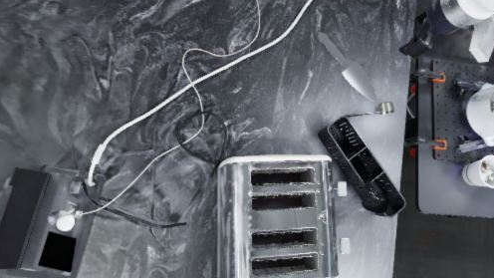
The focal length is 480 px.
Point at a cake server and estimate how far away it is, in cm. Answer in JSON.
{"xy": [353, 76], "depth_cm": 128.8}
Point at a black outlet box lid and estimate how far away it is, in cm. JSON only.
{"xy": [20, 218], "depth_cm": 99.0}
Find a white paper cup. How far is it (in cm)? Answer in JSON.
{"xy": [470, 178], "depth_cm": 135.2}
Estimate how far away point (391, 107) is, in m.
1.259
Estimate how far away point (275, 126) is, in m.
1.207
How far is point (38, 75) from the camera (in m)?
1.099
